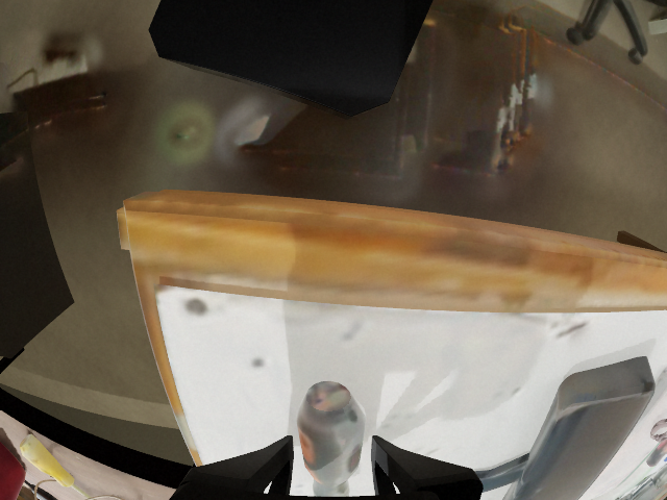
Operator: Using depth, how far is the yellow screwdriver seen at (43, 460) from the dark grey box seen at (590, 396) in mm?
Robot: 439 mm
Operator: Using depth, how far is the spot at pixel (384, 33) from the spot at pixel (609, 372) in mm?
Robot: 697 mm
Operator: Using depth, how far is the spot at pixel (614, 422) from the spot at pixel (245, 55) in mm?
Robot: 788 mm
Operator: Using depth, how far is the spot at pixel (338, 391) from the spot at pixel (279, 26) in mm?
Robot: 709 mm
Operator: distance from camera to the dark grey box seen at (590, 396) in mm?
Robot: 113 mm
Operator: Between the spot at pixel (609, 372) and the spot at pixel (526, 457), which is at greater depth?
Robot: The spot at pixel (526, 457)
Operator: I'd like the distance from the camera to the spot at pixel (614, 422). Use mm.
Robot: 115 mm
Operator: Work out how far the yellow screwdriver seen at (43, 460) is from the camera's viewpoint. Use mm.
Robot: 170 mm
